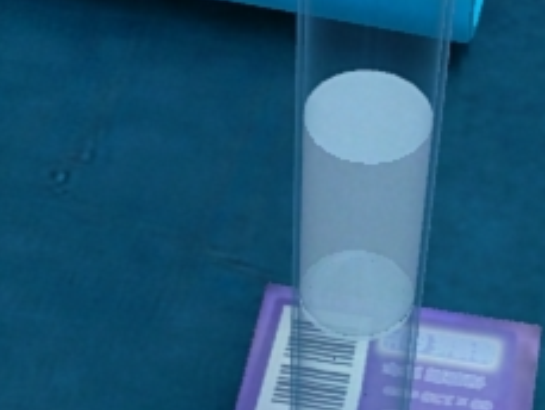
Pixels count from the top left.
How far is the clear tube seen at (365,244) from me, looking through this camera? Tell me briefly.
Answer:
Close to 25.4 cm.
Camera-to-point at (491,234) range? Tell me briefly.
Answer:
51.5 cm.
What's the depth to the point at (29,353)? Tell me briefly.
Answer:
Depth: 49.0 cm.
Say the depth of the point at (496,346). Answer in a sentence.
Answer:
I'd say 43.6 cm.
Are the camera and the point at (265,29) more than 110 cm apart?
Answer:
nope
Range to the point at (277,58)? Answer in a sentence.
Answer:
It's about 56.1 cm away.
How far off is the point at (248,27) from whoever took this picture? Tell me briefly.
Answer:
57.0 cm or so.
